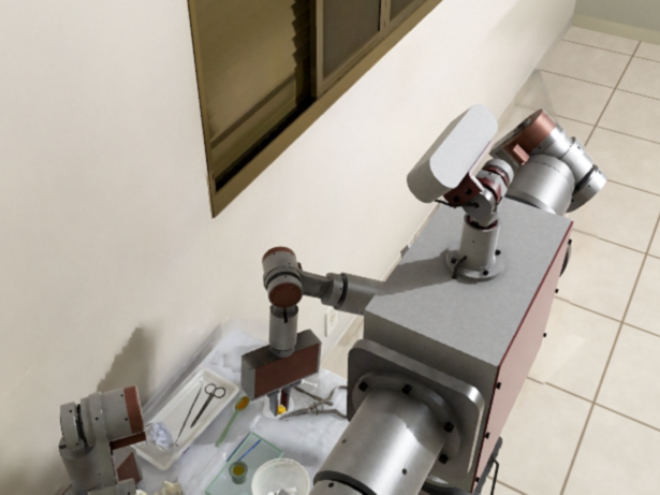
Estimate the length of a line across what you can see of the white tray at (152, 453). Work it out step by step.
Actual size ≈ 23.7 cm
Edge pixels: (146, 459), (221, 375)
Size in pixels = √((221 − 146)² + (459 − 375)²) = 113 px
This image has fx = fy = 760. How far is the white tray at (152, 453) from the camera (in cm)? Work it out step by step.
Depth = focal length × actual size / size in pixels = 760 × 23.7 / 113 = 159.4 cm
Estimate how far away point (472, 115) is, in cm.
89.2
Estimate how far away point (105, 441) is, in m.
1.028
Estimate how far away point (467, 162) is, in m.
0.849
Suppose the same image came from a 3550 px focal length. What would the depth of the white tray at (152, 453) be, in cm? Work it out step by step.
Depth = focal length × actual size / size in pixels = 3550 × 23.7 / 113 = 744.6 cm
